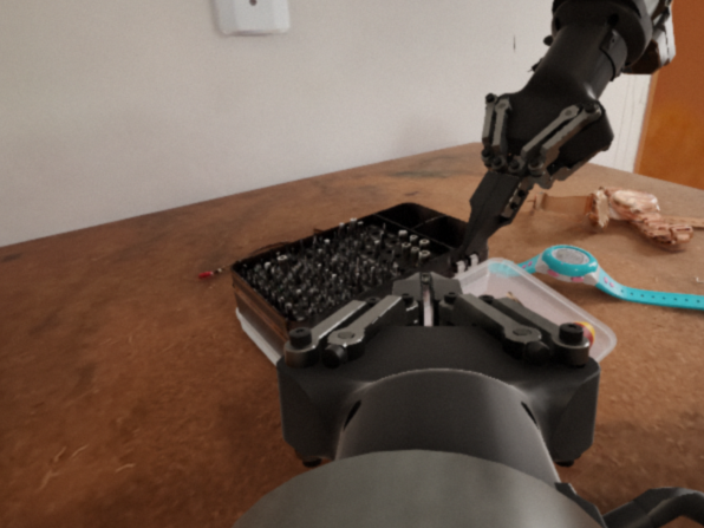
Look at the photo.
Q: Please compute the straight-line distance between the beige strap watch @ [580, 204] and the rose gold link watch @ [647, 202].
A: 6.9 cm
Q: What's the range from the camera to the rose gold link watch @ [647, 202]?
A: 39.1 cm
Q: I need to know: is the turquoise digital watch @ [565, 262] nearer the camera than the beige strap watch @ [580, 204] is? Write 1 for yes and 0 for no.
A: 1
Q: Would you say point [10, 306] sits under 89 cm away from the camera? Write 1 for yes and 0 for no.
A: 1
